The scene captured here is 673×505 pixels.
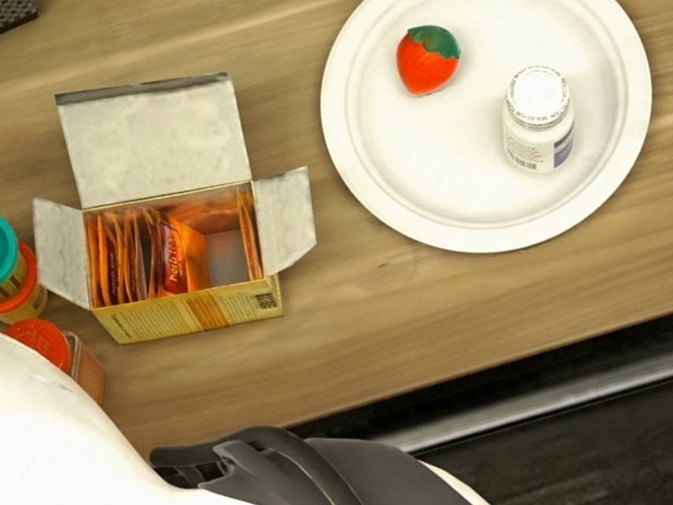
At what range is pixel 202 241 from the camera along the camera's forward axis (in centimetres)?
118.5

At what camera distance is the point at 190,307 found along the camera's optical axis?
3.671ft

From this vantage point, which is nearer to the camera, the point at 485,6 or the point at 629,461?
the point at 485,6

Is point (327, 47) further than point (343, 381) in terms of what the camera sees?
Yes

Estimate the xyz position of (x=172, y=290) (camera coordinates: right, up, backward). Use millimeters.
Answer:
(-103, -24, -1123)

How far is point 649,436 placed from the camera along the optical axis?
85.78 inches

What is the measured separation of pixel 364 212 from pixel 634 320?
0.192 m

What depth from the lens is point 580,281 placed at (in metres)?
1.153

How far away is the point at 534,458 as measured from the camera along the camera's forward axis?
2.186m

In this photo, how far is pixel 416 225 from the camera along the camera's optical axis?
45.54 inches

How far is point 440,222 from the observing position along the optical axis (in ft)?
3.806

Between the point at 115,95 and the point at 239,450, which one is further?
the point at 115,95

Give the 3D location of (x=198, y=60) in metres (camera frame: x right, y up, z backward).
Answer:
(-0.095, 0.133, -1.235)

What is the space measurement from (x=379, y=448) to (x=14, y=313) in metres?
0.662

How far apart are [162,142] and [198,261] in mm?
96

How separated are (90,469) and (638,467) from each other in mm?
1717

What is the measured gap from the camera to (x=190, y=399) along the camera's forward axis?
115.8 cm

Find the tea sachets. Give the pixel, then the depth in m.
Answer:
(181, 273), 1.136 m
